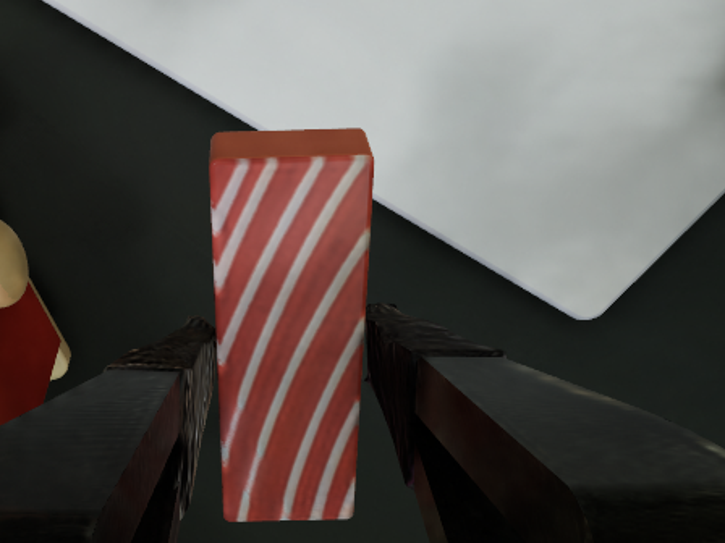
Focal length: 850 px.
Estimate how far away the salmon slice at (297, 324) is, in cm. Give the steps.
Physical size ~ 2.4 cm
Opposite edges: (215, 326), (364, 323)
Apparent size = sqrt((364 - 215)**2 + (326 - 323)**2) = 149 px
Depth = focal length * physical size / apparent size = 850 * 2.4 / 149 = 13.7 cm
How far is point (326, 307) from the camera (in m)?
0.136
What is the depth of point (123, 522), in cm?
8.7
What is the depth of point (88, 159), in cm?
26.9
